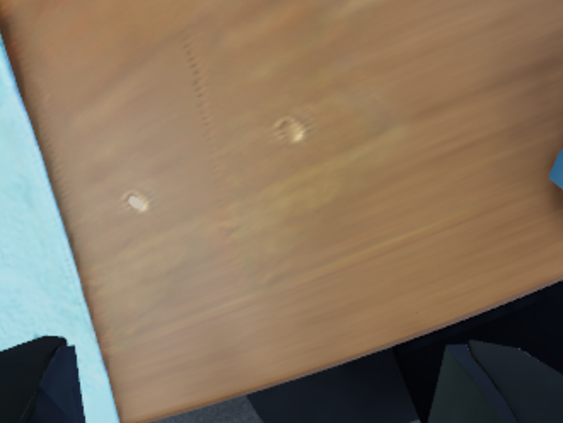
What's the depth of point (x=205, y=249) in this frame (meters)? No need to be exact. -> It's 0.17 m away.
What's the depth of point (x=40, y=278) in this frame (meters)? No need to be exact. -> It's 0.17 m away.
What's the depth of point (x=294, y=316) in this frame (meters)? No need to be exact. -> It's 0.17 m away.
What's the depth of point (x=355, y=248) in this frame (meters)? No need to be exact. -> It's 0.16 m away.
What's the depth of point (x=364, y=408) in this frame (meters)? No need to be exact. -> It's 0.87 m away.
